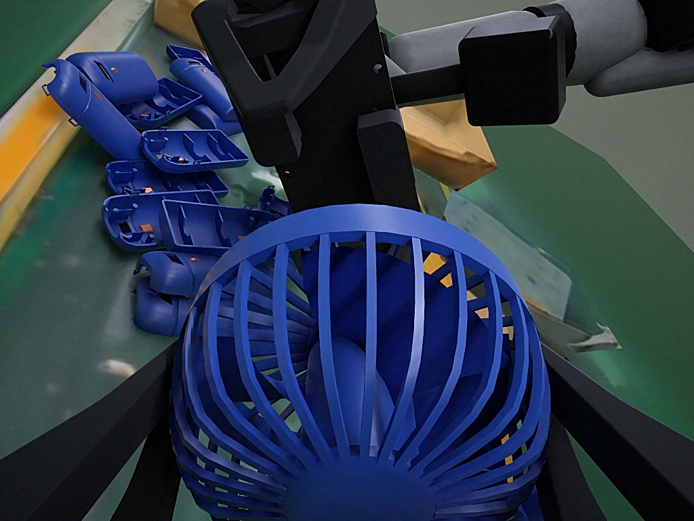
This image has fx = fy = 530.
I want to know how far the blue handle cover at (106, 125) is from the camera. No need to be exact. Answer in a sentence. That's 37 cm.
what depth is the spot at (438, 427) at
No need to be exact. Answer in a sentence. Its depth is about 12 cm.
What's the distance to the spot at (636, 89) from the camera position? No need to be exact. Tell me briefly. 43 cm.
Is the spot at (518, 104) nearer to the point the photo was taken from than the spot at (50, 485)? No
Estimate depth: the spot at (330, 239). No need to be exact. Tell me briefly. Approximately 10 cm.
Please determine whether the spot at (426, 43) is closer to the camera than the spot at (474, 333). No
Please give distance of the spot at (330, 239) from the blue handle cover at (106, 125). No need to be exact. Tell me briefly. About 33 cm.
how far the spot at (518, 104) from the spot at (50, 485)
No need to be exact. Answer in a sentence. It's about 22 cm.
